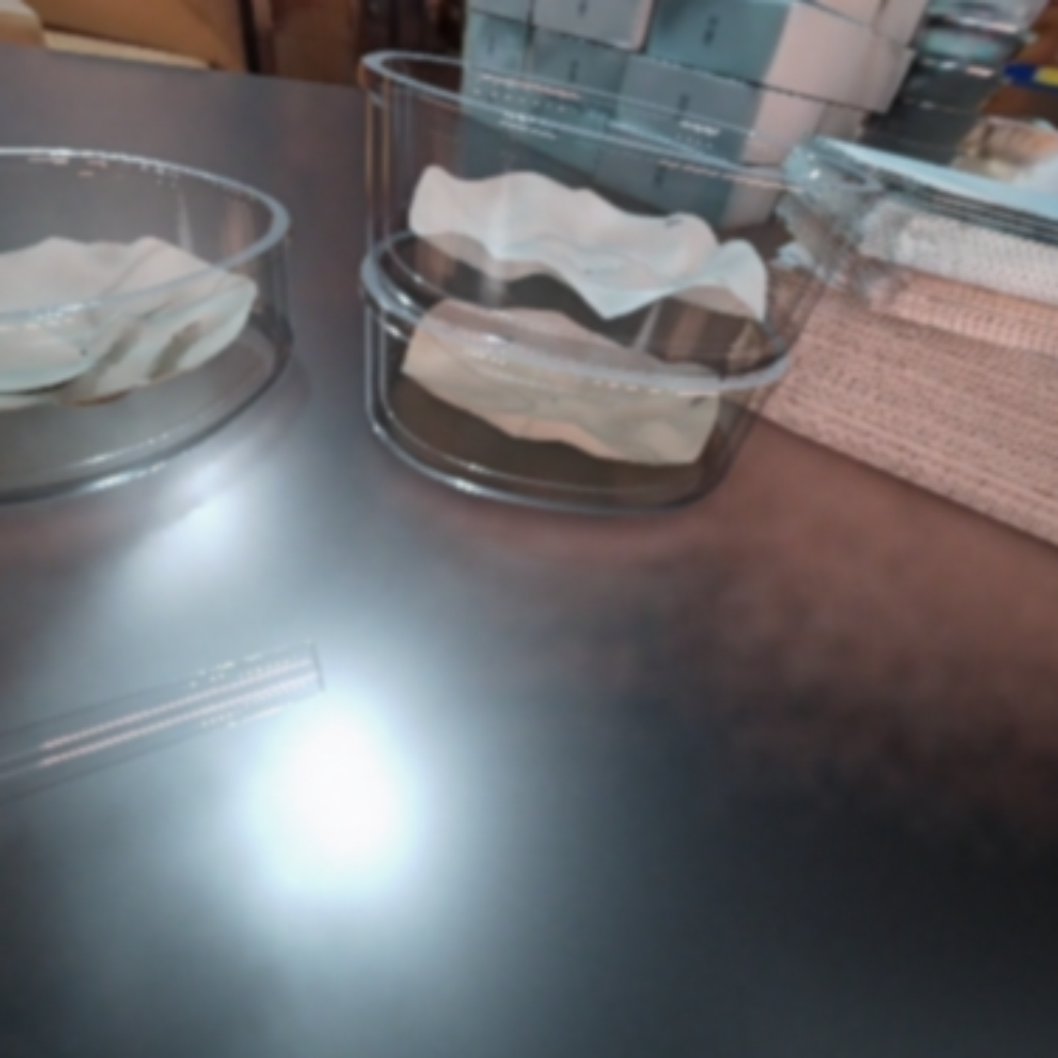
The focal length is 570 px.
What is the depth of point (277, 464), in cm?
20.1
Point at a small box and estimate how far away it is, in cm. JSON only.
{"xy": [763, 29], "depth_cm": 52.8}
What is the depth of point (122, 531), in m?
0.166
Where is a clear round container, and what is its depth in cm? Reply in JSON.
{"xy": [655, 275], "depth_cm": 14.9}
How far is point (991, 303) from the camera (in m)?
0.225
